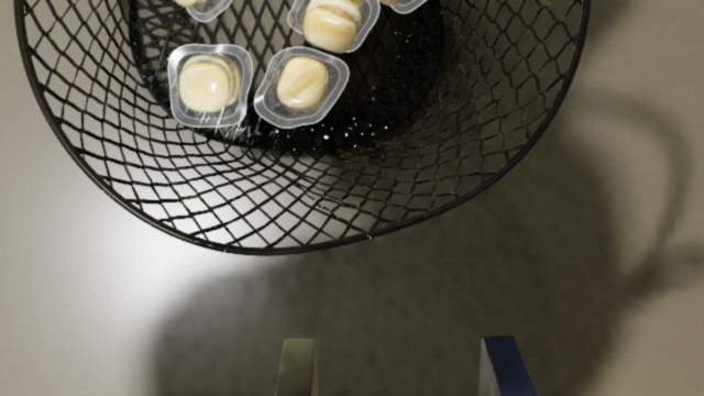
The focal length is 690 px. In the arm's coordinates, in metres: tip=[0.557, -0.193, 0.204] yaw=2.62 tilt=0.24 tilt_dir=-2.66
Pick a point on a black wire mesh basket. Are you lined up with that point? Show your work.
Black wire mesh basket: pixel (51, 119)
Where the gripper would land: (321, 222)
Gap right in the image ≈ -0.100 m
Gap up in the image ≈ 0.057 m
Image right, in the arm's axes = (cos(yaw), sin(yaw)) = (cos(2.62), sin(2.62)) = (-0.867, 0.498)
Image up, in the arm's axes = (-sin(yaw), cos(yaw)) = (-0.498, -0.867)
Move = gap right × image right + gap up × image up = -0.100 × (-0.867, 0.498) + 0.057 × (-0.498, -0.867) = (0.058, -0.099) m
Goal = tip + move = (0.557, -0.193) + (0.058, -0.099) = (0.615, -0.292) m
Distance to move = √(0.058² + (-0.099)²) = 0.115 m
Lined up (within 0.02 m)? 0.115 ≥ 0.02, so no
